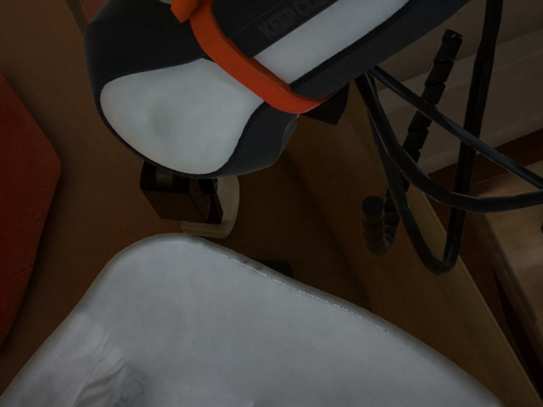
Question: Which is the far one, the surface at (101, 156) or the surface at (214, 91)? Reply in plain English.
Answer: The surface at (101, 156) sits farther back.

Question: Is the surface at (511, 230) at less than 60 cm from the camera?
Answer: No

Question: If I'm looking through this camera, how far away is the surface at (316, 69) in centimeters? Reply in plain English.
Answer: About 81.9 cm.

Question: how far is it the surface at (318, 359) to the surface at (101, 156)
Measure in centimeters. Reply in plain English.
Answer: I get 35.7 cm.

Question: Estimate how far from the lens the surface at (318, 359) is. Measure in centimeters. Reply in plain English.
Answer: Approximately 92.5 cm.

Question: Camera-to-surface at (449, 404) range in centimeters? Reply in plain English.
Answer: The depth is 89.4 cm.

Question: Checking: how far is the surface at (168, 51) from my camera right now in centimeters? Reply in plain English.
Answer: It's 85.2 cm away.

